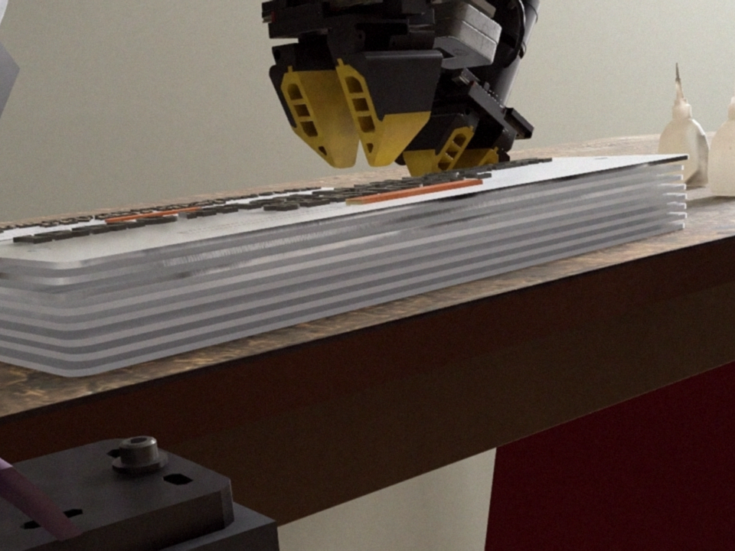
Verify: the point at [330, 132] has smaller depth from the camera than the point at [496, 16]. yes
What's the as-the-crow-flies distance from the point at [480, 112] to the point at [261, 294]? 44.3 centimetres
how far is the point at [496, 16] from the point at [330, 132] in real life 35.6 centimetres
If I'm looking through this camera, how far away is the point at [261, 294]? 55.8 centimetres
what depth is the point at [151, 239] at 53.6 centimetres
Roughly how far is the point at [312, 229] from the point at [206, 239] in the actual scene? 7.7 centimetres
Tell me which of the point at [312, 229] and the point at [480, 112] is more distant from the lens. the point at [480, 112]
